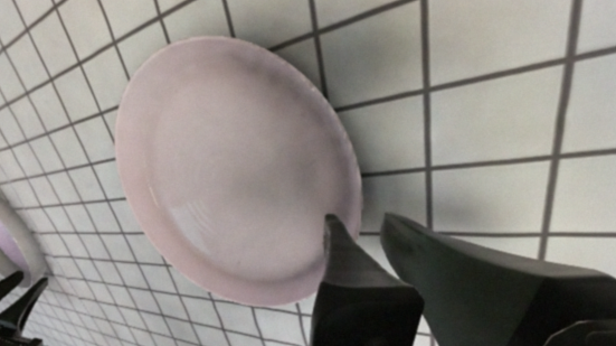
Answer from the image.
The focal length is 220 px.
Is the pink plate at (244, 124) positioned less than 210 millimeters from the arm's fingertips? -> yes
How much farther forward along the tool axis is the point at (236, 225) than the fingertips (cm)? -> That'd be 5.2 centimeters.
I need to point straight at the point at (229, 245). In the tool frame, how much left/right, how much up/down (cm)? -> Aligning the claw with the point at (229, 245) in the gripper frame takes 8.4 centimeters left and 4.9 centimeters down.
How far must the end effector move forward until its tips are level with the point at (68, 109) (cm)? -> Looks like 12.0 centimeters.
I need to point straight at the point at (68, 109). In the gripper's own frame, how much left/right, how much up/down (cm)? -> The sideways and vertical offset from the gripper's axis to the point at (68, 109) is 23.3 centimeters left and 5.8 centimeters up.
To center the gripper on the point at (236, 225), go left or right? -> The answer is left.
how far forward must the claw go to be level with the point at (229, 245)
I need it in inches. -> Around 2.2 inches forward.
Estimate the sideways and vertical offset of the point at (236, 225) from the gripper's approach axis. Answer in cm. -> The gripper should go 7.6 centimeters left and 2.8 centimeters down.
